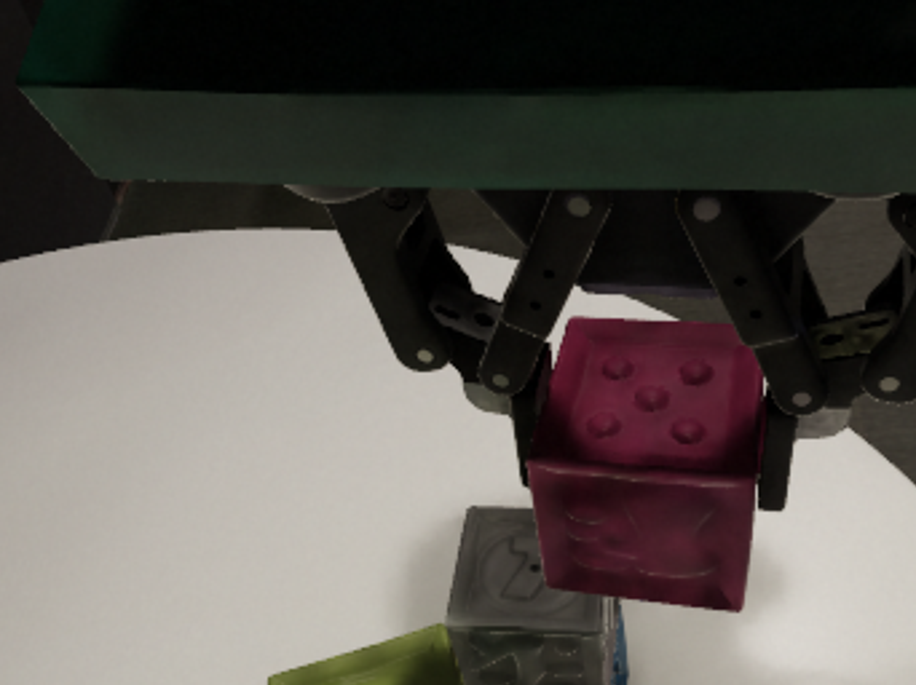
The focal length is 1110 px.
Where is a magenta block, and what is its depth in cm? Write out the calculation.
Position in the image: (638, 432)
Opposite edges: (633, 599), (653, 321)
Size in pixels = √((653 - 633)² + (599 - 321)²) = 279 px
Real size ≈ 7.4 cm
Distance = focal length × real size / size in pixels = 1110 × 7.4 / 279 = 29.4 cm
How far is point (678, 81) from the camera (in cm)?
10.6
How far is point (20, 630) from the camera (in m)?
0.548
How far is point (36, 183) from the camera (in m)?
1.854
